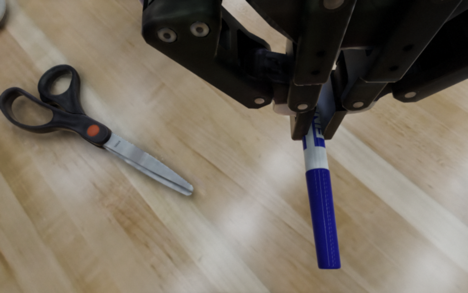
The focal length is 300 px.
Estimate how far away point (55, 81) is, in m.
0.288
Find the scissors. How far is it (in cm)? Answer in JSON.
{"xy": [148, 163], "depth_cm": 23.8}
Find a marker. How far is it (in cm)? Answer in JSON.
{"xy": [313, 141], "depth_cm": 15.3}
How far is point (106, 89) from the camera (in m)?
0.279
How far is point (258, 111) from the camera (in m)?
0.256
